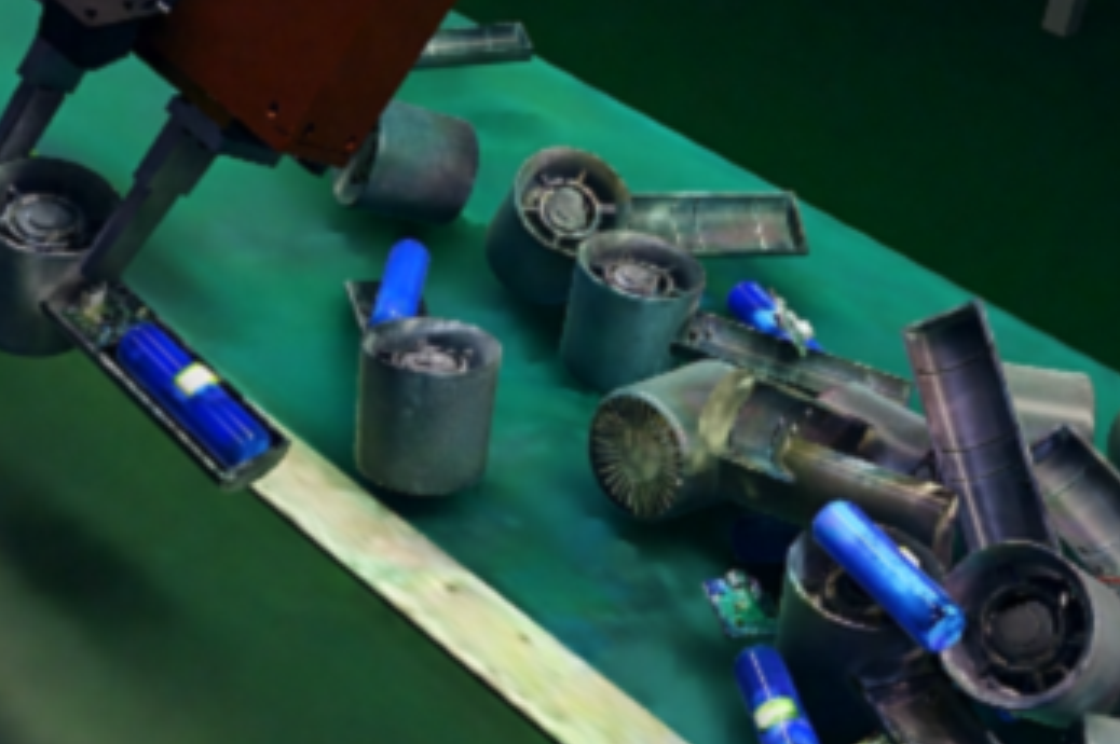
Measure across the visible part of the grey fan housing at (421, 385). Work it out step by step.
Actual size: about 5.2 cm
Edge pixels: (359, 390), (497, 380)
Apparent size = sqrt((497 - 359)^2 + (390 - 380)^2) = 138 px
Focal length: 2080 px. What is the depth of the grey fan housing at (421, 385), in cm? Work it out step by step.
Distance = focal length * actual size / apparent size = 2080 * 5.2 / 138 = 78.4 cm
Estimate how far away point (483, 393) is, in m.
0.778
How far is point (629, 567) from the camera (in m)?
0.773
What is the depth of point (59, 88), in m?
0.746
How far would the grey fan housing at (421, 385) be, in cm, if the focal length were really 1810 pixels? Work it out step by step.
Distance = focal length * actual size / apparent size = 1810 * 5.2 / 138 = 68.2 cm
